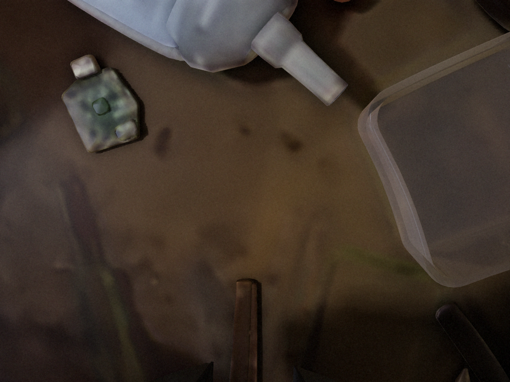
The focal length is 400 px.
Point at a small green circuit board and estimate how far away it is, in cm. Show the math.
Pixel: (97, 119)
Endpoints: (79, 57), (121, 143)
Apparent size = √((121 - 79)² + (143 - 57)²) = 96 px
True size ≈ 2.9 cm
Depth = focal length × true size / apparent size = 400 × 2.9 / 96 = 12.1 cm
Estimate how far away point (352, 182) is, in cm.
13.4
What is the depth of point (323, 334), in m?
0.14
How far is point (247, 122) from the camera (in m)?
0.13
